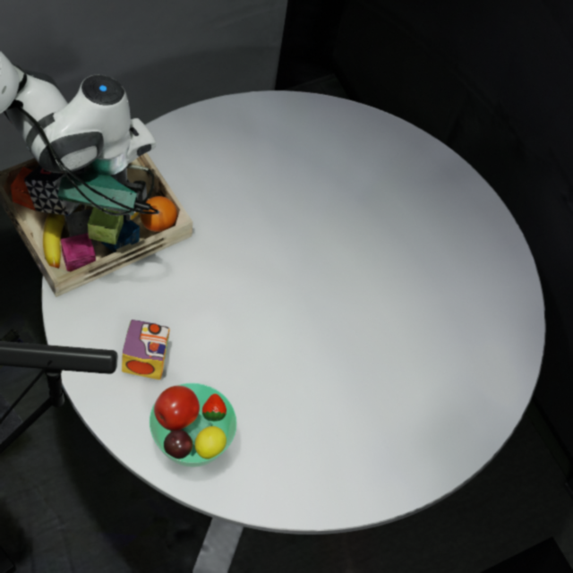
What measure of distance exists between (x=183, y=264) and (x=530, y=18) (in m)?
0.91

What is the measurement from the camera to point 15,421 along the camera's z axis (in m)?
2.01

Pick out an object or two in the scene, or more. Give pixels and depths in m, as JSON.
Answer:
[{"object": "large red toy fruit", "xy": [172, 417], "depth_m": 1.981}, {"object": "dark red toy plum", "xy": [178, 444], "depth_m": 1.980}, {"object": "small red toy fruit", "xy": [216, 414], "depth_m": 2.028}, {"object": "multicoloured toy cube", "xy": [139, 357], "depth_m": 2.076}, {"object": "yellow toy lemon", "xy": [205, 440], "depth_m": 1.987}]

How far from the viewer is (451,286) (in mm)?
2325

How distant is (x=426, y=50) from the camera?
2911 mm

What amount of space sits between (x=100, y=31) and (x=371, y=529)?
141.0 centimetres

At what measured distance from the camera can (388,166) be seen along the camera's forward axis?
2461mm

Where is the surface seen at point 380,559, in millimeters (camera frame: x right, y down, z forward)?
(226, 658, 2778)

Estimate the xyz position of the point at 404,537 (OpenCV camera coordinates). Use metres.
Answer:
(0.288, 0.614, 2.813)

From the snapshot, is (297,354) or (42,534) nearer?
(297,354)

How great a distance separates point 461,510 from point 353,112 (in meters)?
1.04

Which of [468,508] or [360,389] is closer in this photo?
[360,389]

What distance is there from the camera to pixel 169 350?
7.144 ft

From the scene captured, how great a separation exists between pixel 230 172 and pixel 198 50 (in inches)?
33.44

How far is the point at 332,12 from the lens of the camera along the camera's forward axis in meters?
3.30

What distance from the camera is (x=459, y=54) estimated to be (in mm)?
2766

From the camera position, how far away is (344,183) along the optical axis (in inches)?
95.49

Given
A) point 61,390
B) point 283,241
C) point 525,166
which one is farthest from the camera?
point 525,166
